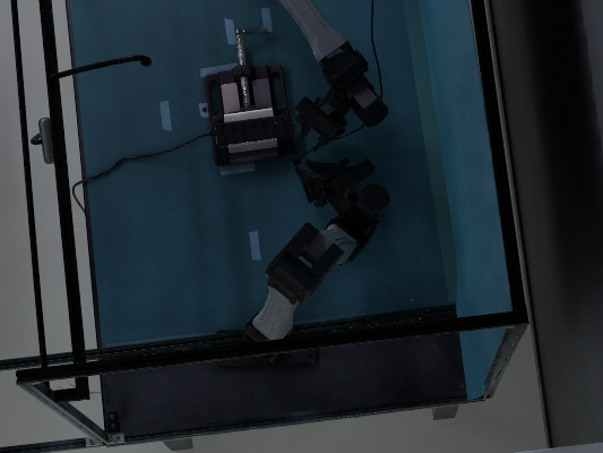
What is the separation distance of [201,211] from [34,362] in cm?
45.8

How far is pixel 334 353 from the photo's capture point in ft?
14.363

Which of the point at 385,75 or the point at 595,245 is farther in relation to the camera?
the point at 385,75

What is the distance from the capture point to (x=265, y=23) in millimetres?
4511

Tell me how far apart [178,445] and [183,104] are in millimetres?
894

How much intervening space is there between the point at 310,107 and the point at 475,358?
0.594 meters

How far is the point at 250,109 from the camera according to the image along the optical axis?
4424 millimetres

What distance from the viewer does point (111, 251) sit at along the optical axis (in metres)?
4.431

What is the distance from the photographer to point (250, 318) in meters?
4.395

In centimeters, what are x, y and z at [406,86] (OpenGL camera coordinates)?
(21.6, 28.7, -447.5)

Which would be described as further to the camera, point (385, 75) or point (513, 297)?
point (385, 75)

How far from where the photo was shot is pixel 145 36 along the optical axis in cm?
451.5

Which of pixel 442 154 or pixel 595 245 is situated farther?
pixel 442 154

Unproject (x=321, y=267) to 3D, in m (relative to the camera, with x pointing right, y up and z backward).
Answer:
(0.038, -0.076, -4.014)

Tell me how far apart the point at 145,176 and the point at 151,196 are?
0.044 metres

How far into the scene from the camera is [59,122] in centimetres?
369.5

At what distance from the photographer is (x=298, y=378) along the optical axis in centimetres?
437.1
